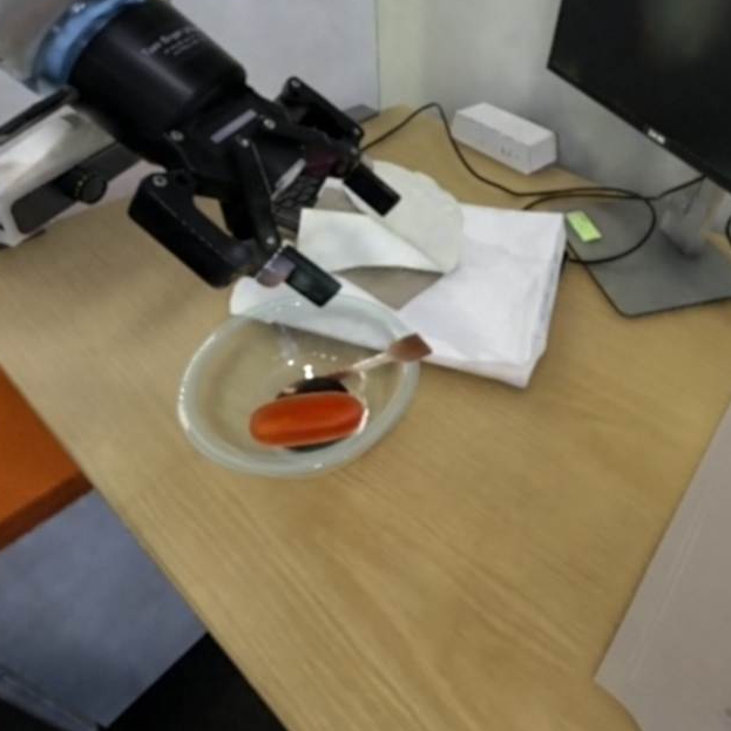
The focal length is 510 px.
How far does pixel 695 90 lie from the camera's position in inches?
15.96

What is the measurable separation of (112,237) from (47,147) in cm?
41.2

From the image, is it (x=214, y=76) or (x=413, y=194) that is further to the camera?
(x=413, y=194)

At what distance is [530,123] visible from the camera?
2.508ft

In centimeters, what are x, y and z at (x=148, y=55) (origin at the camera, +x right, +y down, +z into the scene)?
(-9.8, -15.4, 25.3)

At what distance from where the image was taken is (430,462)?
1.493 feet

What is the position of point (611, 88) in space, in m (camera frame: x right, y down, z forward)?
(0.308, -0.348, 0.522)

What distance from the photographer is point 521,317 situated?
0.481 meters

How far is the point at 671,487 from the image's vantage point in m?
0.410

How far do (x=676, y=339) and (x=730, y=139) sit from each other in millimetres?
225

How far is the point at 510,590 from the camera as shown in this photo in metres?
0.385

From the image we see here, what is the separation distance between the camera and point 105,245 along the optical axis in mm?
689

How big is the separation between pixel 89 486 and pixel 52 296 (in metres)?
0.215

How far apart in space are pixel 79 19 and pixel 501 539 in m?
0.407

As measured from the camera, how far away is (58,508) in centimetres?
68.9
